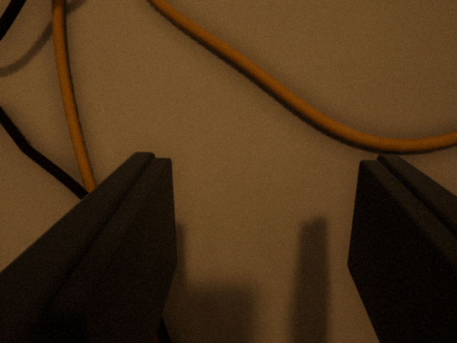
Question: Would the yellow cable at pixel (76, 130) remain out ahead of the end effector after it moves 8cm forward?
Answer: no

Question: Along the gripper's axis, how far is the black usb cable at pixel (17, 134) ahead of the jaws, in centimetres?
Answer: about 4.8cm

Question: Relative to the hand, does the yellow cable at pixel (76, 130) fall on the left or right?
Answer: left

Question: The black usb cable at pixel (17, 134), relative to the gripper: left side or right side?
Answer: left

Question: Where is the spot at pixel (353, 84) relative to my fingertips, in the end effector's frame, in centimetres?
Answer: right by 2.7cm, up by 1.8cm, forward by 4.9cm

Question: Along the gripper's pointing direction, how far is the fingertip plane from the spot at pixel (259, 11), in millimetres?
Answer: about 60mm

